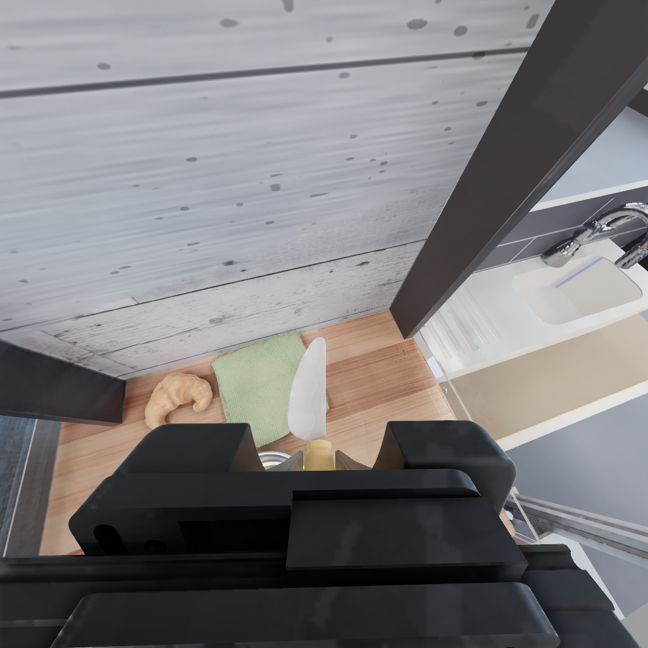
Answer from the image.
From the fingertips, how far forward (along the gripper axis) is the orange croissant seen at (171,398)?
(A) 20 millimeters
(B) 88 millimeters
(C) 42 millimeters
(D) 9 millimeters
B
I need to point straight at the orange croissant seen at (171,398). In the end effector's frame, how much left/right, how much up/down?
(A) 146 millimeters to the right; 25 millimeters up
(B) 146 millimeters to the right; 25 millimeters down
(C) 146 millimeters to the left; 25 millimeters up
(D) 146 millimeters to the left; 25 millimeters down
D
